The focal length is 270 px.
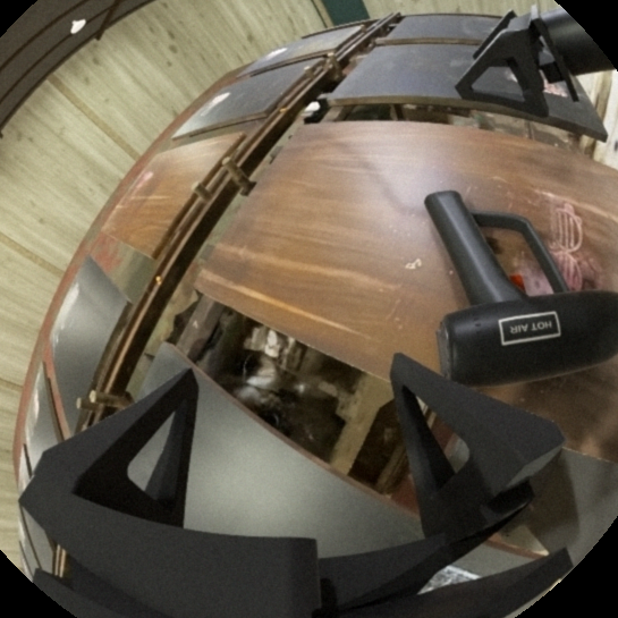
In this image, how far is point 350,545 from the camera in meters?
0.19

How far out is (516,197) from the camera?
0.24 metres

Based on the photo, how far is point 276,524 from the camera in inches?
8.73

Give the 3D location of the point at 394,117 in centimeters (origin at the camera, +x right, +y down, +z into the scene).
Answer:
(53.4, -114.8, 128.8)

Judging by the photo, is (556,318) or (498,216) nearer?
(556,318)

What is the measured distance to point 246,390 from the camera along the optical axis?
754 millimetres

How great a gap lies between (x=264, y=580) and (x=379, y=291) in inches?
10.84

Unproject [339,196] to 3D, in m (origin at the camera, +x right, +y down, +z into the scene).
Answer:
(0.044, -0.157, 0.355)

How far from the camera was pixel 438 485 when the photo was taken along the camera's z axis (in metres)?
0.08

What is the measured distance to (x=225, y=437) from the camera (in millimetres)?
285

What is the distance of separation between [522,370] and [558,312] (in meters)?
0.05

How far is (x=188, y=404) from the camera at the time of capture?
0.10 metres

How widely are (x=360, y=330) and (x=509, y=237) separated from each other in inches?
8.01

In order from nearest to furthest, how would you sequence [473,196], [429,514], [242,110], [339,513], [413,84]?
[429,514]
[339,513]
[473,196]
[413,84]
[242,110]

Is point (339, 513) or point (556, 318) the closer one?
point (556, 318)

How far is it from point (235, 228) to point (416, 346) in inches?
13.16

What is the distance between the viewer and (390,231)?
11.92 inches
